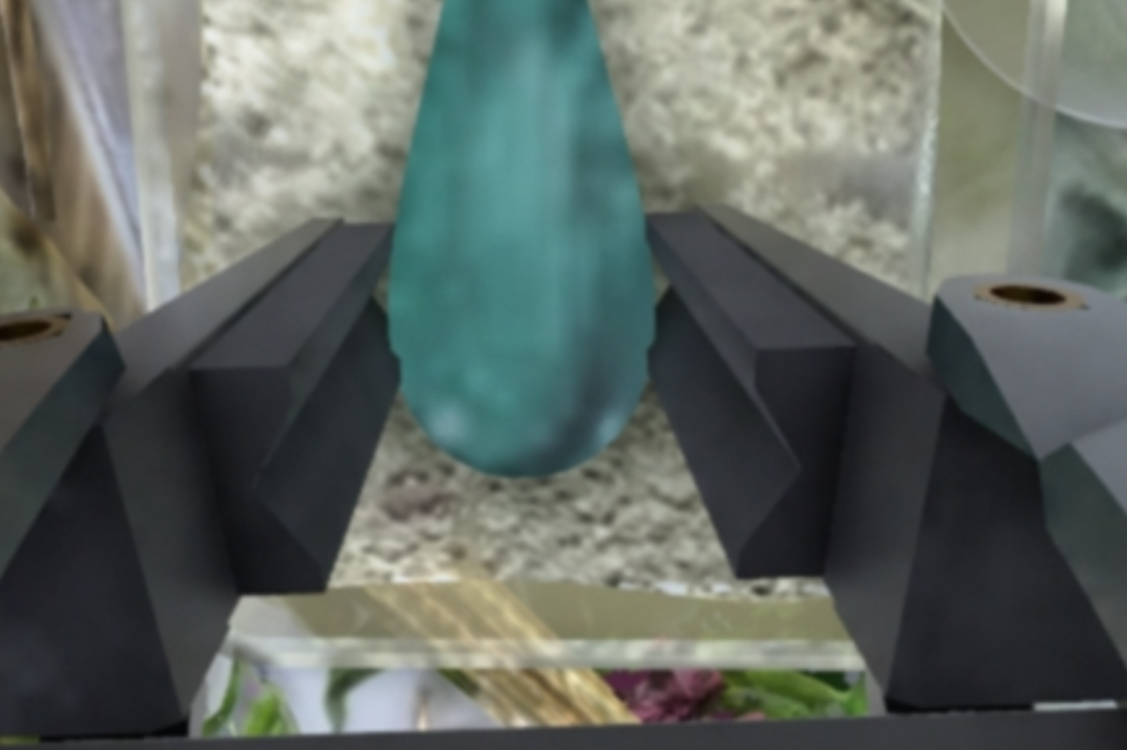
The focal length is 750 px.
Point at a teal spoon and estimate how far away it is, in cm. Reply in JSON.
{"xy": [491, 208], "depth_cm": 11.1}
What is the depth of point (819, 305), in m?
0.063
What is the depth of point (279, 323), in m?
0.066
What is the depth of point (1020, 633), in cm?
5.0
